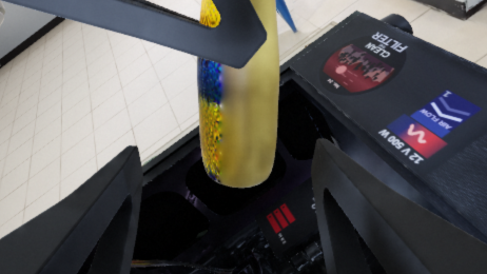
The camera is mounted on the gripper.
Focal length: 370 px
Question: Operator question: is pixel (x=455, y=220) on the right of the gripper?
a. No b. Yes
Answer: b

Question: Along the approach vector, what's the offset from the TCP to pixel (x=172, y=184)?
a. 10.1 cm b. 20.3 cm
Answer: b

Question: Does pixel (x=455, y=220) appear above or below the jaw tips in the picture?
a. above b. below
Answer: b

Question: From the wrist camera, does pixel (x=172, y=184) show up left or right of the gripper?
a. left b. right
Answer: a

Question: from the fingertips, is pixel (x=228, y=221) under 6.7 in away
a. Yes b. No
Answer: b

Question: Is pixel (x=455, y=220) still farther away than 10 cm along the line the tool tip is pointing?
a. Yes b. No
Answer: b

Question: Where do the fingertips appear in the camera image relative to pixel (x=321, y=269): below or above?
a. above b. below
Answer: a

